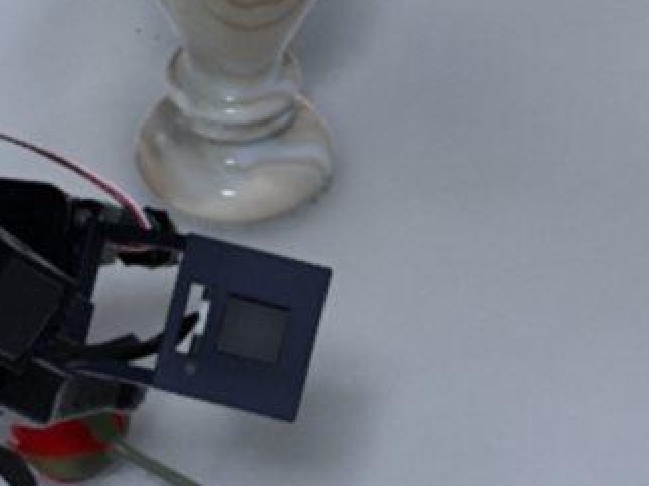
### I need to know if the red rose @ 93,442 is closer than 50 cm to the camera. (yes/no)
No

### distance from camera to the spot at 629,440 in centimetres? No need to be exact. Reply in plain English.
It's about 101 cm away.

### Give me the depth of the spot at 358,179. Give it in centimetres. No need to be exact. Reply in plain English.
Close to 110 cm.

